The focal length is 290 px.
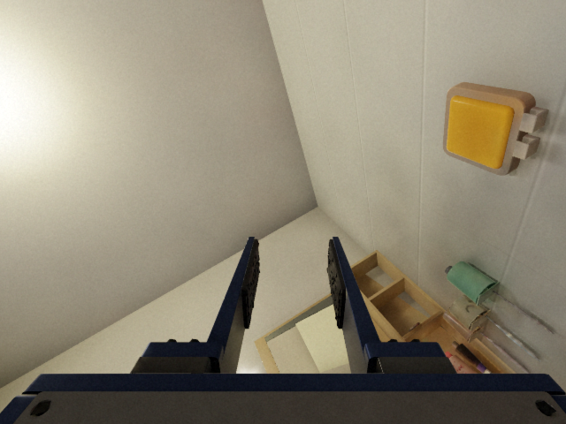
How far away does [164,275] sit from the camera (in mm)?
1770

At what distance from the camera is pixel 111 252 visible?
155.9cm

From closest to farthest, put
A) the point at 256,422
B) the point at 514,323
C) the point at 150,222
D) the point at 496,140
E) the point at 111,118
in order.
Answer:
the point at 256,422 < the point at 496,140 < the point at 514,323 < the point at 111,118 < the point at 150,222

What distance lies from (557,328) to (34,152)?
1.858 m

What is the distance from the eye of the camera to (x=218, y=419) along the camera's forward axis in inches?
2.92

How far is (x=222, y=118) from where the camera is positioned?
1.452m

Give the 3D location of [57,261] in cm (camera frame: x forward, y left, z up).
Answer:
(146.6, 111.9, -24.7)

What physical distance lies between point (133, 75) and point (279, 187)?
3.059 ft

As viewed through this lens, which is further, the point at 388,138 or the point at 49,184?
the point at 49,184

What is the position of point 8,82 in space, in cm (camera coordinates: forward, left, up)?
(107.8, 99.4, 47.0)

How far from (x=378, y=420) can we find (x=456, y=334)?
1.322 metres

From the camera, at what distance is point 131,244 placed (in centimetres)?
158.2

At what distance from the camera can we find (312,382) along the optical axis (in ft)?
0.270

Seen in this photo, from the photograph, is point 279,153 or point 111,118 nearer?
point 111,118

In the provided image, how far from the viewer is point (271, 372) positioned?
1271 millimetres

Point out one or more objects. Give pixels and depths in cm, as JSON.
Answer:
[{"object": "dark tube", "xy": [477, 364], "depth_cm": 98.1}, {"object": "green container", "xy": [468, 278], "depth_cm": 81.6}]

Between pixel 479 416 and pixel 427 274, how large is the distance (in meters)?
1.197

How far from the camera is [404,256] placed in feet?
4.033
